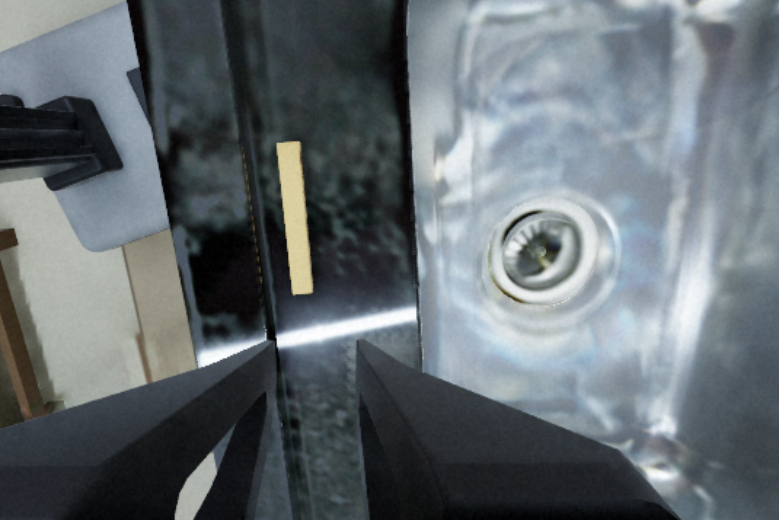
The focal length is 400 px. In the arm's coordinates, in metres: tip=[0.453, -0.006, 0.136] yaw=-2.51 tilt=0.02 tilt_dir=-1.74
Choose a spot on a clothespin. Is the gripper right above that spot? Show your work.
Clothespin: at (290, 159)
Where the gripper would land: (324, 250)
Error right in the image ≈ -0.016 m
Error up in the image ≈ 0.050 m
Image right, in the arm's axes = (cos(yaw), sin(yaw)) = (cos(-2.51), sin(-2.51)) = (-0.807, -0.590)
Image up, in the arm's axes = (-sin(yaw), cos(yaw)) = (0.590, -0.807)
Move = error right · image right + error up · image up = -0.016 · (-0.807, -0.590) + 0.050 · (0.590, -0.807) = (0.042, -0.031) m
New position = tip + move = (0.453, -0.006) + (0.042, -0.031) = (0.495, -0.037) m
Distance to move = √(0.042² + (-0.031)²) = 0.052 m
Lined up (within 0.02 m)? 0.052 ≥ 0.02, so no
